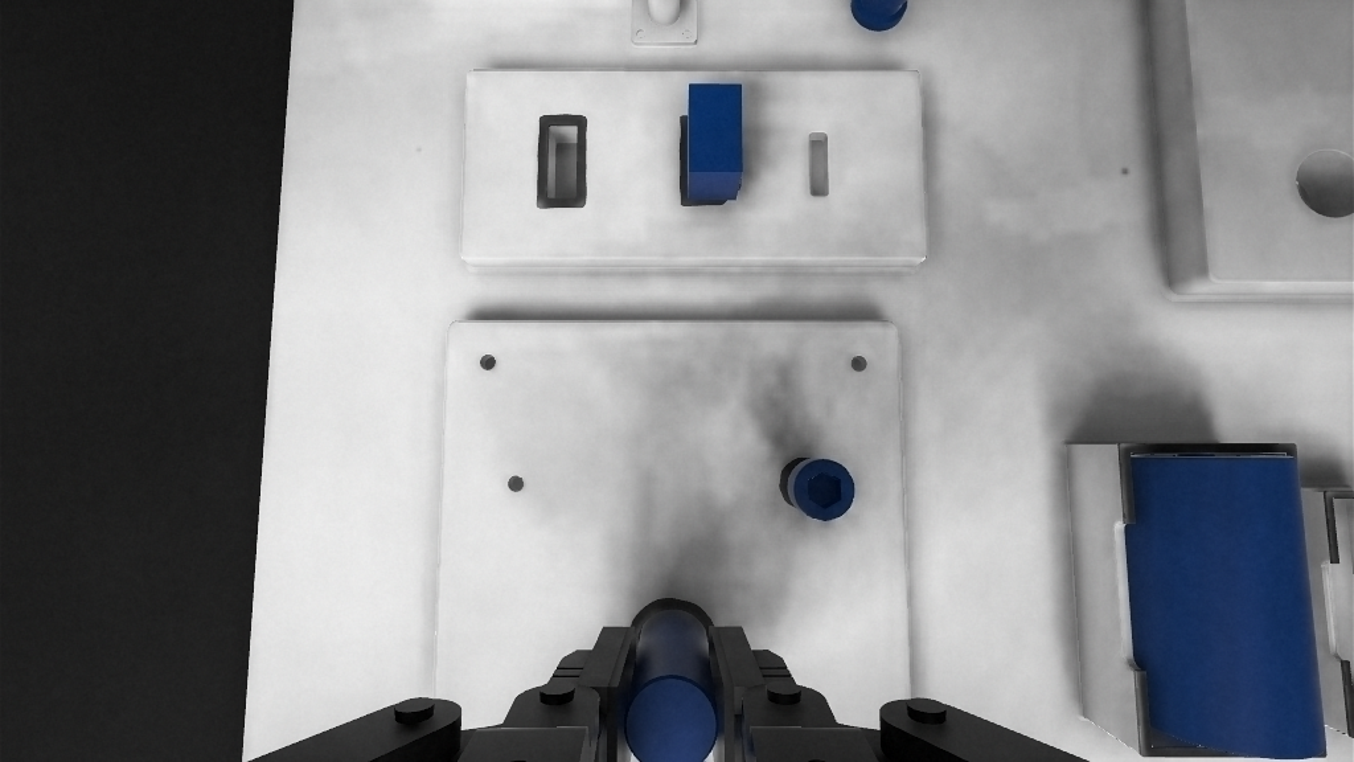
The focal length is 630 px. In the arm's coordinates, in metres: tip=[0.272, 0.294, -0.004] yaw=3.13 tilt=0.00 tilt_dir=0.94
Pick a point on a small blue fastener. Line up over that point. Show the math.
Small blue fastener: at (816, 496)
Spot straight below the gripper: (673, 644)
Error right in the picture ≈ 0.031 m
Error up in the picture ≈ 0.037 m
Picture right, in the arm's axes = (cos(yaw), sin(yaw)) = (cos(3.13), sin(3.13)) = (-1.000, 0.012)
Picture up, in the arm's axes = (-sin(yaw), cos(yaw)) = (-0.012, -1.000)
Move = error right × picture right + error up × picture up = 0.031 × (-1.000, 0.012) + 0.037 × (-0.012, -1.000) = (-0.031, -0.037) m
Goal = tip + move = (0.272, 0.294) + (-0.031, -0.037) = (0.241, 0.257) m
Distance to move = √((-0.031)² + (-0.037)²) = 0.048 m
Lined up to begin with (within 0.02 m)? 0.048 ≥ 0.02, so no
